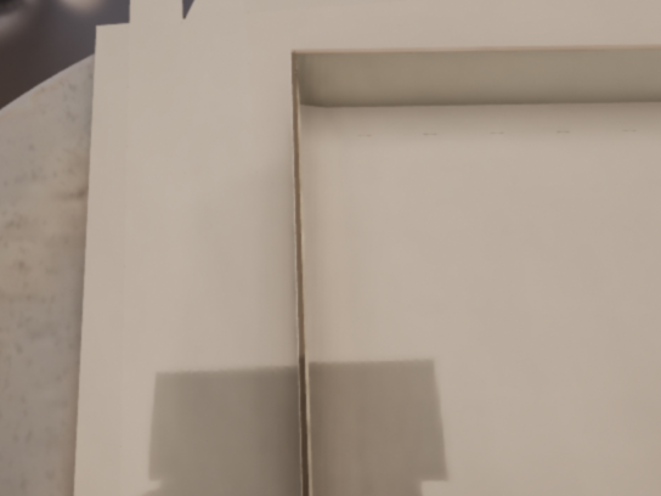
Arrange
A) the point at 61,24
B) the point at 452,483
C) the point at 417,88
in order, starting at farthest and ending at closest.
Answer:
the point at 61,24 → the point at 417,88 → the point at 452,483

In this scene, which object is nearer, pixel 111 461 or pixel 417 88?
pixel 111 461

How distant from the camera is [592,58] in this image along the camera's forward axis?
19.9 centimetres

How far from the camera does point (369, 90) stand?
20.6 cm

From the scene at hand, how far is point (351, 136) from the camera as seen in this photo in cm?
21.0

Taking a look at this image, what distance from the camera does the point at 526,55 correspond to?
195 mm

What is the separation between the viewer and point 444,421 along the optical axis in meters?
0.17

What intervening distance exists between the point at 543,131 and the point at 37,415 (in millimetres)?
225

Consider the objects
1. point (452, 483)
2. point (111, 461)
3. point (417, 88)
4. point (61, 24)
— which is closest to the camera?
point (452, 483)

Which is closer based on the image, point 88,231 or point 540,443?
point 540,443

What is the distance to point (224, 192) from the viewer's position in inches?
8.82

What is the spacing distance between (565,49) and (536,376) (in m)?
0.12

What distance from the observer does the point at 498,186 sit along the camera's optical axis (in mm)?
204

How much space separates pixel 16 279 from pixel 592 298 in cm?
22.3

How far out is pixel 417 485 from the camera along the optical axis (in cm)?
15.9

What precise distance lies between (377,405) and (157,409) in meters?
0.08

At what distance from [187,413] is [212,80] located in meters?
0.15

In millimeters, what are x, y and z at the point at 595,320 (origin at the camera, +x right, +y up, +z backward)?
(92, -25, -184)

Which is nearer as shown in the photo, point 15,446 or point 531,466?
point 531,466

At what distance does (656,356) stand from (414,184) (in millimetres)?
102

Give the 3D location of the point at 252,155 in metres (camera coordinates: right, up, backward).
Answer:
(-0.035, 0.041, -0.232)

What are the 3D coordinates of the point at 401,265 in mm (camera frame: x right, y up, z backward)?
(25, -6, -189)

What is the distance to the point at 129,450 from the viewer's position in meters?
0.18
